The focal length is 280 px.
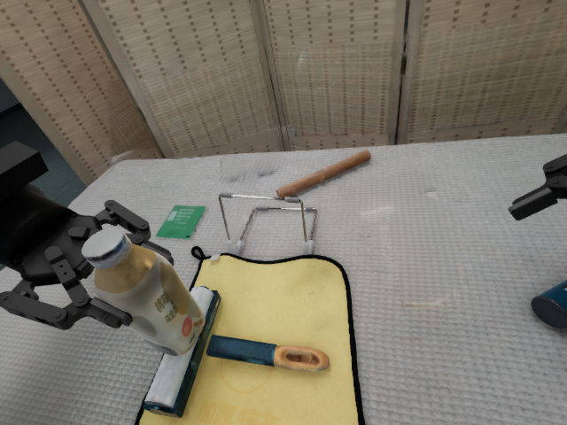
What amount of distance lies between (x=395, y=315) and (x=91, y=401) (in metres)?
0.443

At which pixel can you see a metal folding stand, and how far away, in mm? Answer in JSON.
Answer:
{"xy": [237, 247], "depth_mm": 531}

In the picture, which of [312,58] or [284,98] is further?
[284,98]

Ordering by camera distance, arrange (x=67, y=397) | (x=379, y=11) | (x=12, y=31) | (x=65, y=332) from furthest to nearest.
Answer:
1. (x=12, y=31)
2. (x=379, y=11)
3. (x=65, y=332)
4. (x=67, y=397)

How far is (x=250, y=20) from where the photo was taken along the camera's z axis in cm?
91.8

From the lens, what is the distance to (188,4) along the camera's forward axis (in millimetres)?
821

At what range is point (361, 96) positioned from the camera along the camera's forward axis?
2.974ft

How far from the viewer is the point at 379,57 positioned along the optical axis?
807 millimetres

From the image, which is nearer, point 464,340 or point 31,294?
point 31,294

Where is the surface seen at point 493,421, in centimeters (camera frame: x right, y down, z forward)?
(22.2, 22.2, 29.9)

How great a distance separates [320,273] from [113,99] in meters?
1.112

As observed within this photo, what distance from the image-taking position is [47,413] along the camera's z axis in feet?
1.294

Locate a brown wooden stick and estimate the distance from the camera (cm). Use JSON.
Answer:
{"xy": [290, 189], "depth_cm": 61.3}

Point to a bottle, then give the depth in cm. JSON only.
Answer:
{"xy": [171, 333], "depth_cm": 30.4}

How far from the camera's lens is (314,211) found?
582mm

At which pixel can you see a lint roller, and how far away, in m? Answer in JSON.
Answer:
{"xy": [306, 359], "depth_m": 0.368}

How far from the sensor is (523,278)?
1.315ft

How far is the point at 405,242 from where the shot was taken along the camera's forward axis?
1.587 feet

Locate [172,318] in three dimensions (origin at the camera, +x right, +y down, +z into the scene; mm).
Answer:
(-118, 112, 299)

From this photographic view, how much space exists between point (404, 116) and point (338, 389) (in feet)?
2.616

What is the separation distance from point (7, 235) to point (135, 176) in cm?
62.1

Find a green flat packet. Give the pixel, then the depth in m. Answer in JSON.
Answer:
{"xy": [185, 220], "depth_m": 0.632}
